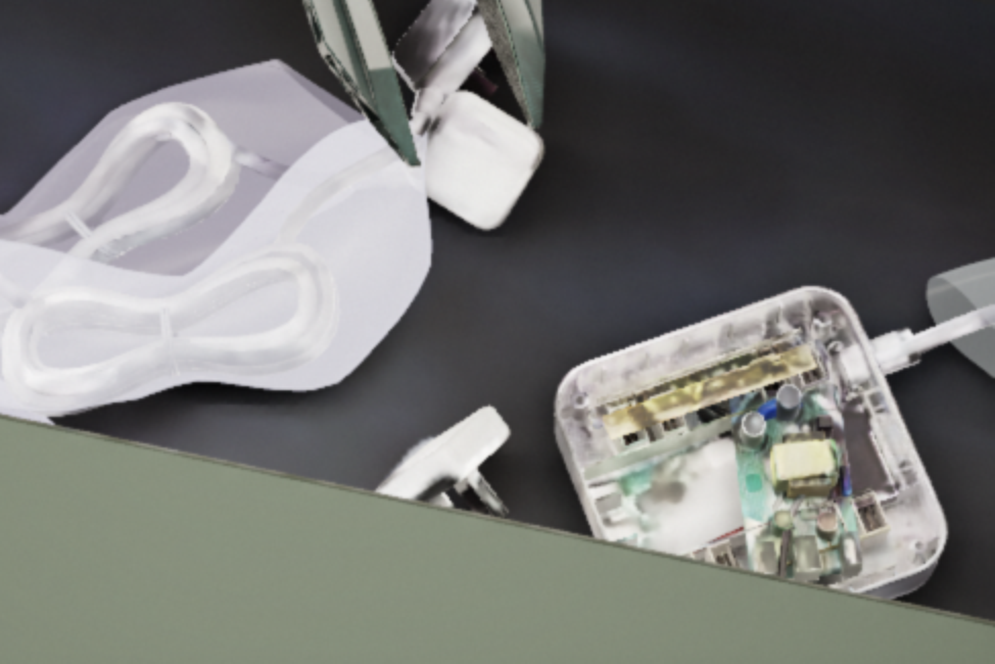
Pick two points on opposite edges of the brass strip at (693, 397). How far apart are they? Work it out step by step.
Physical size ≈ 6.9 cm
Edge pixels: (607, 428), (812, 355)
Size in the image = √((812 − 607)² + (428 − 355)²) = 218 px
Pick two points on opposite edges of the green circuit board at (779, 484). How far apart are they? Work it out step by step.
Physical size ≈ 3.4 cm
Edge pixels: (740, 490), (849, 476)
Size in the image = √((849 − 740)² + (490 − 476)²) = 110 px
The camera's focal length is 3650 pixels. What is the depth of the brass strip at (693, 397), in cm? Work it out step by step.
Depth = focal length × physical size ÷ size in the image = 3650 × 6.9 ÷ 218 = 115.5 cm
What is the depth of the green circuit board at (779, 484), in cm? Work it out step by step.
Depth = focal length × physical size ÷ size in the image = 3650 × 3.4 ÷ 110 = 112.8 cm
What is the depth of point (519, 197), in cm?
120.0
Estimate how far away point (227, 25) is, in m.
1.226
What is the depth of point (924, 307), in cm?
118.0
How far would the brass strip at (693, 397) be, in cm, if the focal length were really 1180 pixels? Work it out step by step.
Depth = focal length × physical size ÷ size in the image = 1180 × 6.9 ÷ 218 = 37.3 cm
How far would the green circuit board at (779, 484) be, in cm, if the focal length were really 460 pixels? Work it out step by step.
Depth = focal length × physical size ÷ size in the image = 460 × 3.4 ÷ 110 = 14.2 cm
